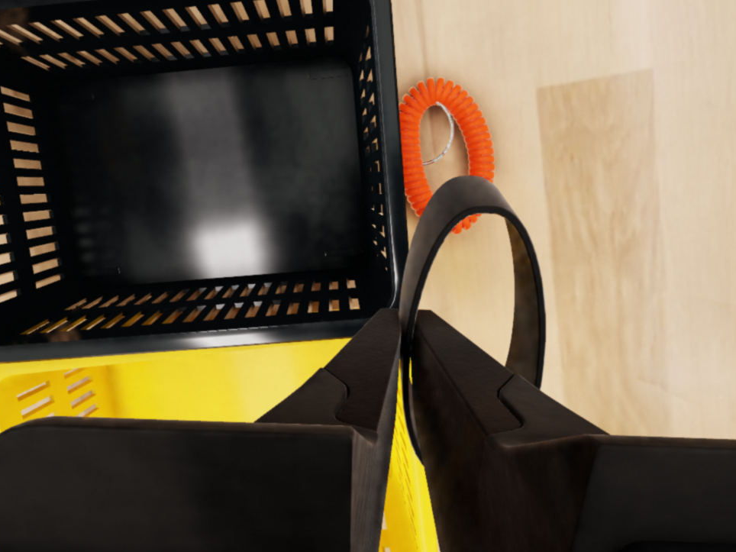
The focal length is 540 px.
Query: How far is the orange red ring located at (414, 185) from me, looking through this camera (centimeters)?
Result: 21.8 cm.
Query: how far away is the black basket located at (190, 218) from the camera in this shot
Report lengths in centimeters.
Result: 22.7 cm.
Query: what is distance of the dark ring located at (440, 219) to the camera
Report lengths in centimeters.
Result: 9.4 cm.
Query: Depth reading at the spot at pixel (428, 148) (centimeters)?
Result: 22.5 cm.
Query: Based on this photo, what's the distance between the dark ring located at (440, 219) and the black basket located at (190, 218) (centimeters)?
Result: 15.9 cm.
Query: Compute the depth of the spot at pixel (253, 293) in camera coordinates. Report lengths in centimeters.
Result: 21.0 cm.
